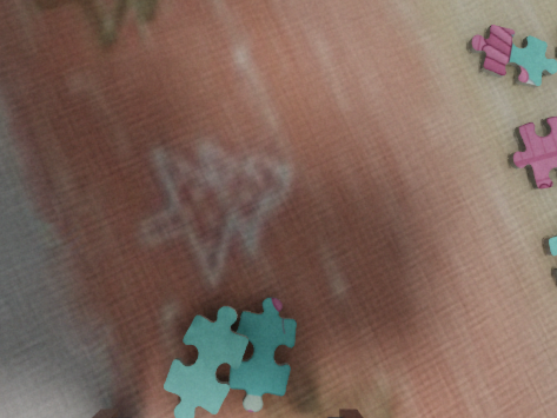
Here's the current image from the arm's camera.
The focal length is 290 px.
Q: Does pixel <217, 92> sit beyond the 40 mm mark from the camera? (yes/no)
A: Yes.
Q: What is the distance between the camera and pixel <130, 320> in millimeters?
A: 71
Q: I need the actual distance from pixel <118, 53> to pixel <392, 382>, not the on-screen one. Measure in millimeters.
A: 118
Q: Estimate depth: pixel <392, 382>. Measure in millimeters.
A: 84
